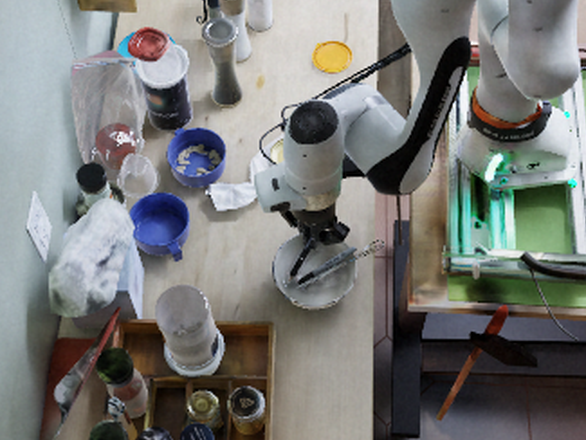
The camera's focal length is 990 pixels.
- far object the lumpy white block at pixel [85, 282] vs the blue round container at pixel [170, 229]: blue round container
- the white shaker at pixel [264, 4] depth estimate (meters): 1.9
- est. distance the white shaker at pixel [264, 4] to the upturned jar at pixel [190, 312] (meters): 0.7
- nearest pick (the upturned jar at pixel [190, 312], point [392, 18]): upturned jar at pixel [190, 312]
